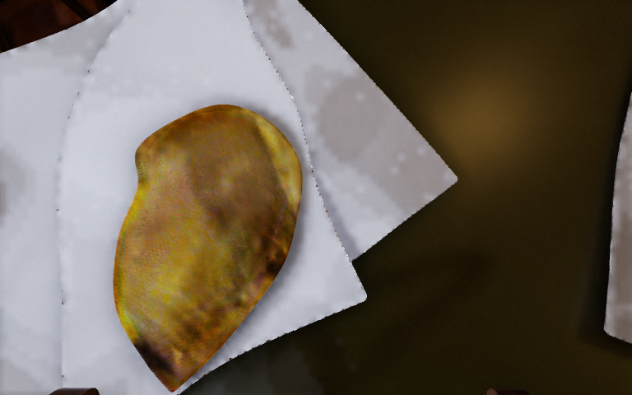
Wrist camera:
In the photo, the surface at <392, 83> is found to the right of the gripper.
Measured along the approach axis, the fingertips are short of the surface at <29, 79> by 85mm.
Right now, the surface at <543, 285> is 94mm from the gripper tips.
